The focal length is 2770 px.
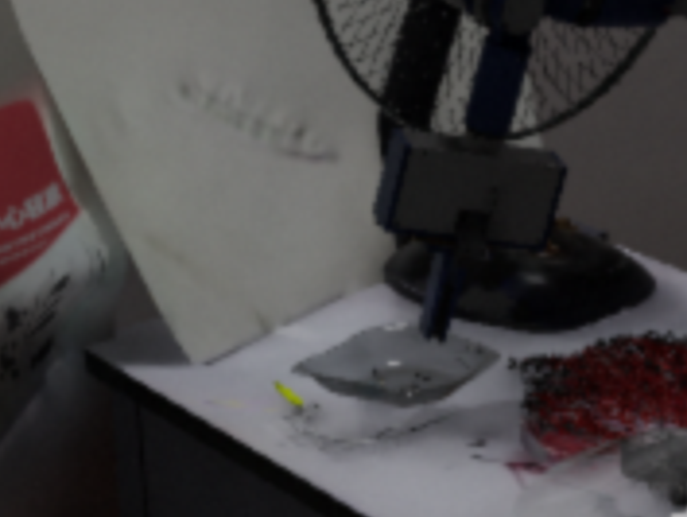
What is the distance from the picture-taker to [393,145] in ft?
8.058

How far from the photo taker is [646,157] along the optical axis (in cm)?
370.5

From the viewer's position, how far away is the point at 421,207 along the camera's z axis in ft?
8.049

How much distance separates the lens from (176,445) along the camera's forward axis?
2636 mm

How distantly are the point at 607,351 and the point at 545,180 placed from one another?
21.2 centimetres

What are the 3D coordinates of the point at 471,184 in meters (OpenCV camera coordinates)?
(0.113, -0.065, 2.456)

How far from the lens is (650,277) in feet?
9.188

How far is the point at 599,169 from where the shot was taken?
12.018ft

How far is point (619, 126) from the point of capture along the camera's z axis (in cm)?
366.4

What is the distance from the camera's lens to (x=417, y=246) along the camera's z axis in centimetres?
282.4

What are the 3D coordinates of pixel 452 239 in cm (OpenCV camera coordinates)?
(9.7, -1.7, 247.3)

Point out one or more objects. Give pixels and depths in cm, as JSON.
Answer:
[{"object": "translucent grey tray", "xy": [436, 363], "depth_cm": 262.8}]

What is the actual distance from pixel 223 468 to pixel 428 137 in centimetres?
37.1
